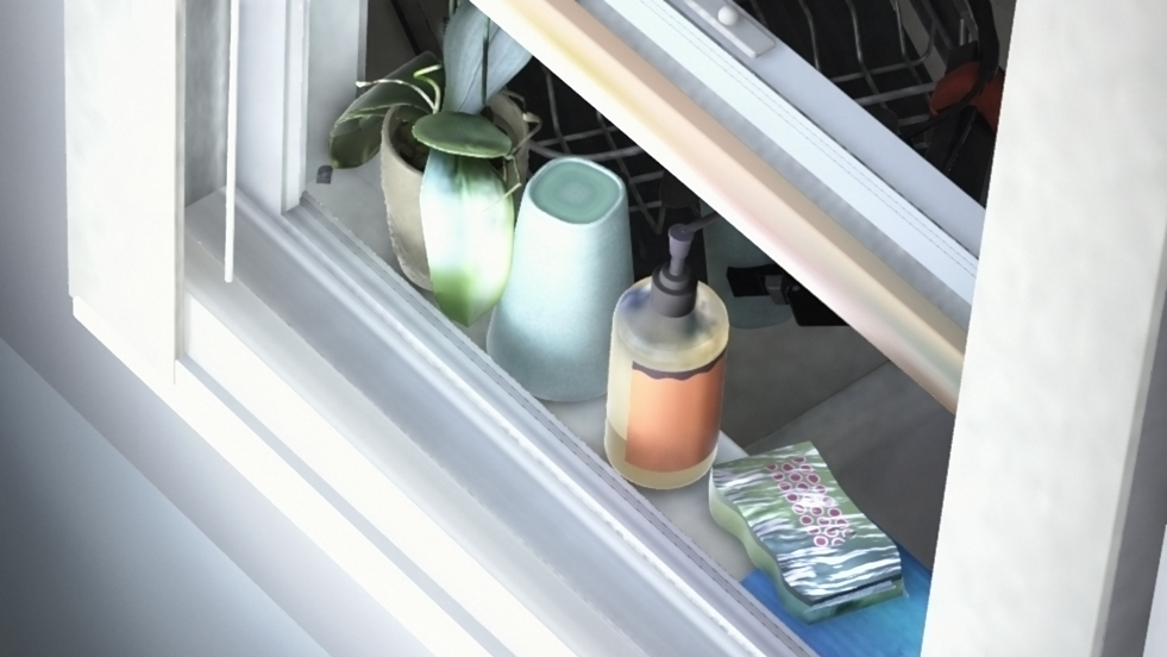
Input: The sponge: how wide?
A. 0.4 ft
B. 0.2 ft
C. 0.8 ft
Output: B. 0.2 ft
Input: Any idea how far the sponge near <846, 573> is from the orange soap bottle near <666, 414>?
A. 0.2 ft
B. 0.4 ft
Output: B. 0.4 ft
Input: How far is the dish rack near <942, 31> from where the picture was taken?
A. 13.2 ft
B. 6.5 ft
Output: A. 13.2 ft
